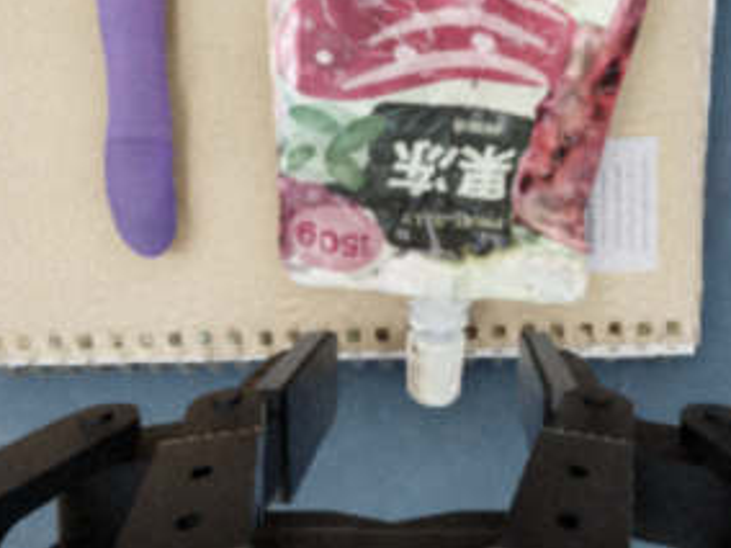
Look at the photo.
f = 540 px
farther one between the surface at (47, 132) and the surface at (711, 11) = surface at (47, 132)
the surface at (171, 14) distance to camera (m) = 0.15
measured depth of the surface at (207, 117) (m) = 0.15
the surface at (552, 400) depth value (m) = 0.10
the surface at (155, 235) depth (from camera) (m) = 0.15
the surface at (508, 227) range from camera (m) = 0.14
